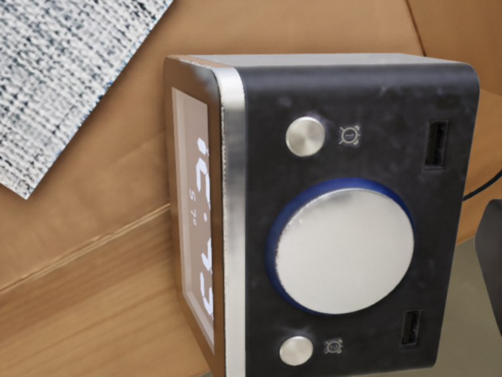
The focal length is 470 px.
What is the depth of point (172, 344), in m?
0.209
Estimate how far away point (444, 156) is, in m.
0.127
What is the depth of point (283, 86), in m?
0.115
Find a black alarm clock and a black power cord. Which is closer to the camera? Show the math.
Black alarm clock: pixel (284, 277), depth: about 12.8 cm
Black power cord: pixel (486, 184), depth: about 19.5 cm
Comparison: 12.8 < 19.5
Closer to the camera: black alarm clock
